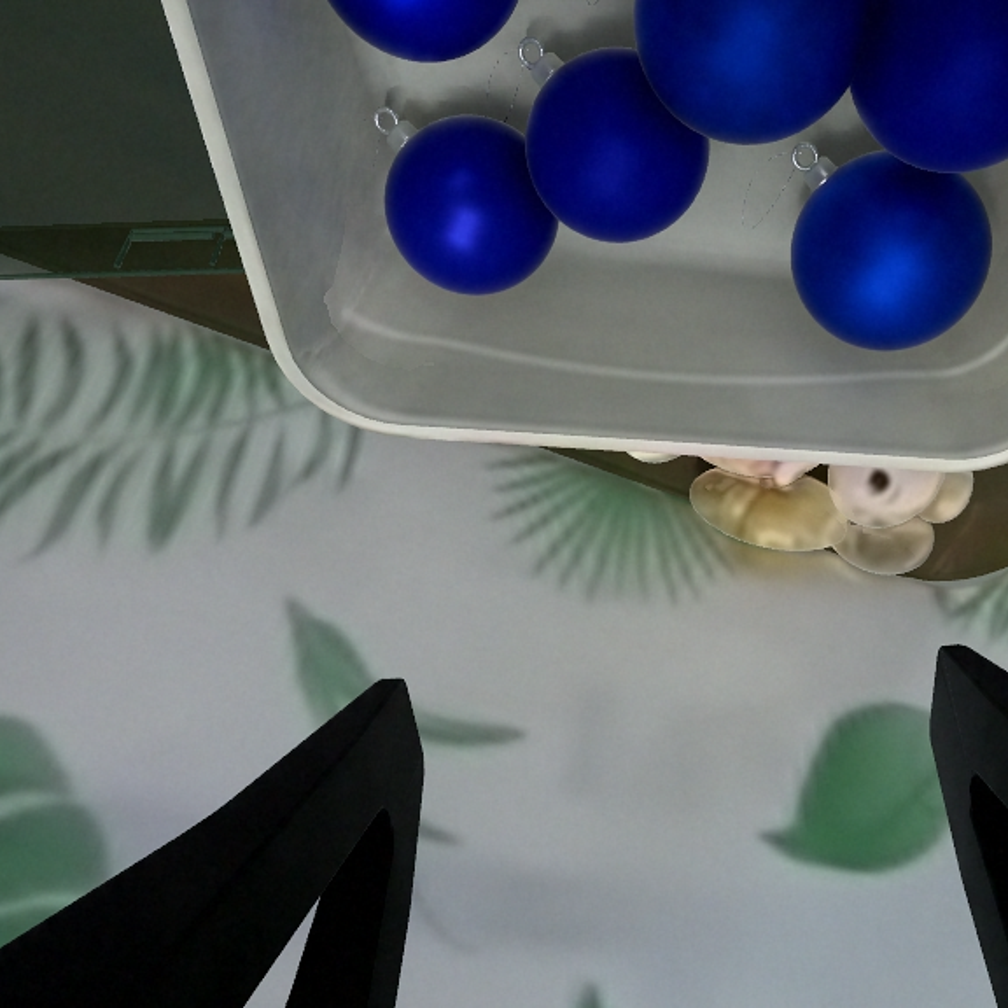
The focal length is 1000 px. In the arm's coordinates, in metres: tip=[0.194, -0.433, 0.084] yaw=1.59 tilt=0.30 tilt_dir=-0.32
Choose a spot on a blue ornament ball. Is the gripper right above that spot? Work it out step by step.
Blue ornament ball: pixel (578, 140)
Going straight down, the gripper lands at: (709, 82)
Offset right in the picture ≈ -0.032 m
Offset up in the picture ≈ -0.019 m
Picture right, in the arm's axes = (cos(yaw), sin(yaw)) = (cos(1.59), sin(1.59)) = (-0.019, 1.000)
Picture up, in the arm's axes = (-sin(yaw), cos(yaw)) = (-1.000, -0.019)
Move = offset right × picture right + offset up × picture up = -0.032 × (-0.019, 1.000) + (-0.019) × (-1.000, -0.019) = (0.020, -0.032) m
New position = tip + move = (0.194, -0.433) + (0.020, -0.032) = (0.214, -0.465) m
Length of the move = √(0.020² + (-0.032)²) = 0.038 m
Lined up (within 0.02 m)? 0.038 ≥ 0.02, so no
